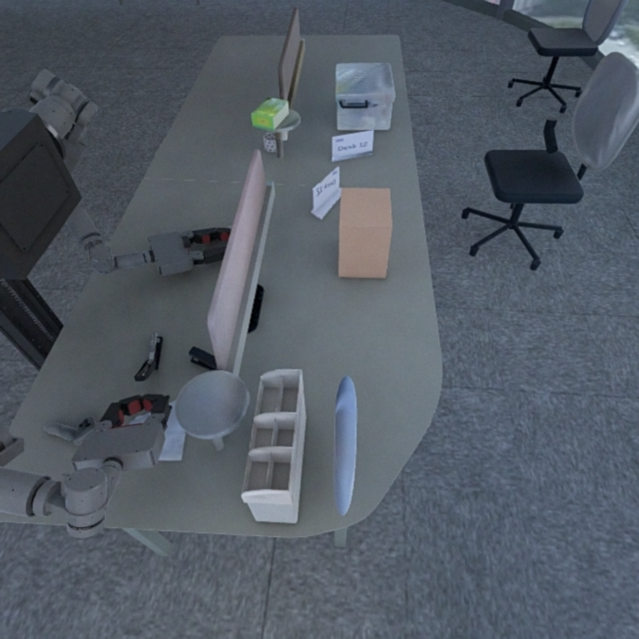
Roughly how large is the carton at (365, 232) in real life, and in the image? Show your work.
Actual size ≈ 29.9 cm
Edges: (364, 277), (366, 188)
Size in the image = √((366 − 364)² + (277 − 188)²) = 89 px
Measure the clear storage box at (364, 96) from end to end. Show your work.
Actual size ≈ 27.5 cm
Edges: (335, 96), (395, 96)
Size in the image = 395 − 335 = 60 px
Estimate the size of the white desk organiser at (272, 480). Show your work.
Actual size ≈ 35.2 cm
Edges: (268, 521), (281, 369)
Size in the image = √((281 − 268)² + (521 − 369)²) = 153 px
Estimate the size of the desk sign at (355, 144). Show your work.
Actual size ≈ 19.0 cm
Edges: (332, 149), (372, 142)
Size in the image = √((372 − 332)² + (149 − 142)²) = 41 px
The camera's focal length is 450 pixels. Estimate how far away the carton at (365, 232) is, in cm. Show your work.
Depth = focal length × actual size / size in the image = 450 × 29.9 / 89 = 151.2 cm
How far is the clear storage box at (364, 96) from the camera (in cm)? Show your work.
Depth = focal length × actual size / size in the image = 450 × 27.5 / 60 = 206.2 cm
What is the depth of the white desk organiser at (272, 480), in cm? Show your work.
Depth = focal length × actual size / size in the image = 450 × 35.2 / 153 = 103.5 cm
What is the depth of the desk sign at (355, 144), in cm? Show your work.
Depth = focal length × actual size / size in the image = 450 × 19.0 / 41 = 208.5 cm
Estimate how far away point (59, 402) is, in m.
1.290
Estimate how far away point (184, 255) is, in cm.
155.4
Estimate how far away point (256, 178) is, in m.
1.480
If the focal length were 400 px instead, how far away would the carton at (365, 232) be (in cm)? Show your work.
Depth = focal length × actual size / size in the image = 400 × 29.9 / 89 = 134.4 cm
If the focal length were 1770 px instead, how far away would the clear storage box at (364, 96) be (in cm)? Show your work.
Depth = focal length × actual size / size in the image = 1770 × 27.5 / 60 = 811.2 cm
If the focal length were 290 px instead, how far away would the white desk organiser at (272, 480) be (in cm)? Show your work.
Depth = focal length × actual size / size in the image = 290 × 35.2 / 153 = 66.7 cm
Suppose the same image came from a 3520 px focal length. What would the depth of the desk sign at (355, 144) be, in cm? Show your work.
Depth = focal length × actual size / size in the image = 3520 × 19.0 / 41 = 1631.2 cm
